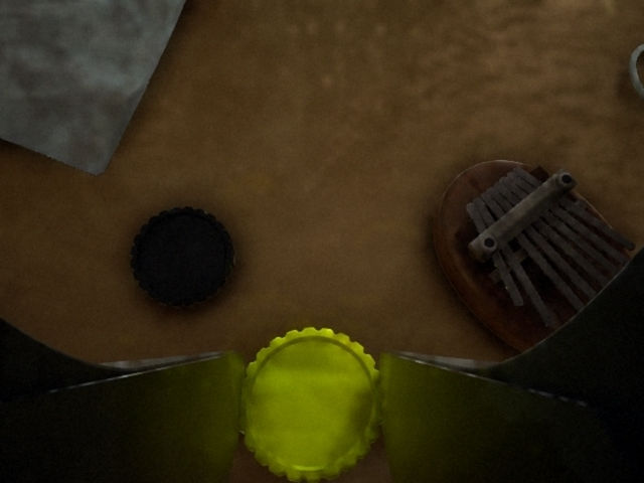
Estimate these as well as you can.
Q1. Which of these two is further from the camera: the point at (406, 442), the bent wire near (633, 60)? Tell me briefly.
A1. The farther one is the bent wire near (633, 60).

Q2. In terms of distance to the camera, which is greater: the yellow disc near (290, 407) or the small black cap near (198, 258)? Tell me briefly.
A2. The small black cap sits farther back.

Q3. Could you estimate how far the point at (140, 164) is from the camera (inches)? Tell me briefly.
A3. It's roughly 7.2in from the lens.

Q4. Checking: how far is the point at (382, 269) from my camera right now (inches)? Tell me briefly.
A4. 6.9in.

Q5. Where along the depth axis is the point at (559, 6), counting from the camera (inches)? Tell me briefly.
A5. The point at (559, 6) sits about 8.3in away.

